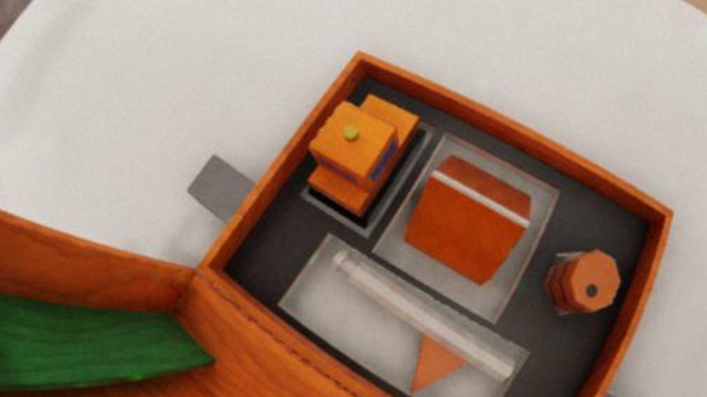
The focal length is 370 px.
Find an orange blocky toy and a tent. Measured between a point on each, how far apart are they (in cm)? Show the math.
Orange blocky toy: at (371, 152), depth: about 9.2 cm
Tent: at (492, 210), depth: about 8.2 cm
Gap in the image plane: about 3.2 cm
Depth gap = 9.2 - 8.2 = 1.0 cm
Distance = sqrt(gap in the image plane^2 + depth gap^2) = sqrt(3.2^2 + 1.0^2) = 3.4 cm
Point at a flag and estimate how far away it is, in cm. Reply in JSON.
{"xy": [445, 341], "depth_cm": 8.6}
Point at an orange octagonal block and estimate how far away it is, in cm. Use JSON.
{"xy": [572, 294], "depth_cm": 7.1}
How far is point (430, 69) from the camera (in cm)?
13.7
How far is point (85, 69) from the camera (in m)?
0.193
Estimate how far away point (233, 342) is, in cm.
8.6
